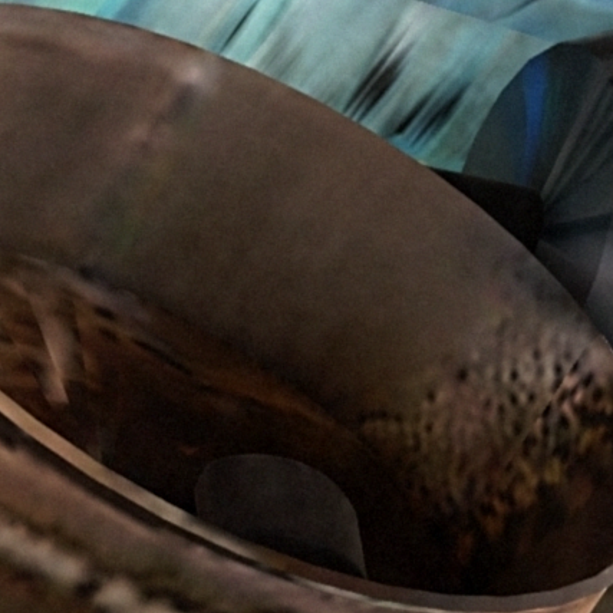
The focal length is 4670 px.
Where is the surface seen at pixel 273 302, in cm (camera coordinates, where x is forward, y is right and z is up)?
(59.4, -0.4, 0.1)

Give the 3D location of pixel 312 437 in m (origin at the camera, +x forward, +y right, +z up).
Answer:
(0.588, 0.001, -0.016)

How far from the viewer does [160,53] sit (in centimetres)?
57.7

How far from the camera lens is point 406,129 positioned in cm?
66.5

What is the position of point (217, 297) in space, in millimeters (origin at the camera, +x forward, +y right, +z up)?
(595, -11, 1)

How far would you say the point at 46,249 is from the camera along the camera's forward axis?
0.59m

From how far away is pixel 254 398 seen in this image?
1.933 feet

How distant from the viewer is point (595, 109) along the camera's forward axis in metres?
0.60

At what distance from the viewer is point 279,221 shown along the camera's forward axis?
58.9 centimetres

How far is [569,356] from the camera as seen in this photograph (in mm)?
569

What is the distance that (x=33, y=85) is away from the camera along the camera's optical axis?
573mm

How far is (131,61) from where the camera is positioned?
22.69 inches
